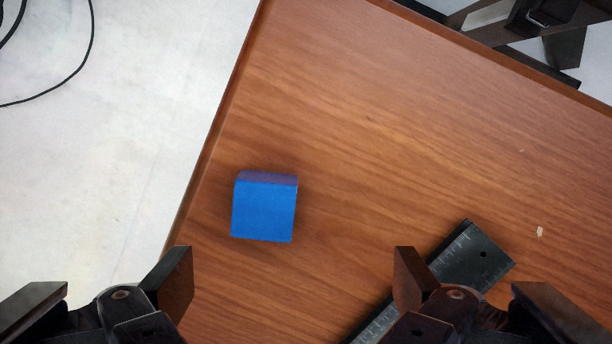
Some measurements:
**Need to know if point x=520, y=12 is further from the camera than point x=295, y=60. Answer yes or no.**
yes

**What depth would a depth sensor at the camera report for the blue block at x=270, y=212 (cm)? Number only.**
19.4

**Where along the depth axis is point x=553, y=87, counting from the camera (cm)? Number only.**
21.6

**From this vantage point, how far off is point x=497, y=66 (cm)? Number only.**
21.3

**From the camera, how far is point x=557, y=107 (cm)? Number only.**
21.8

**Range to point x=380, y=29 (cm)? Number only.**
20.7

